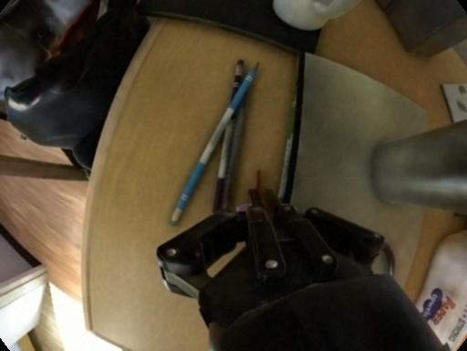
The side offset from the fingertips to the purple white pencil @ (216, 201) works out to 40mm left.
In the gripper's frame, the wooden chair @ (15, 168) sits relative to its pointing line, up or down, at 23mm up.
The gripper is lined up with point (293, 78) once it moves 46mm right and 117mm up.
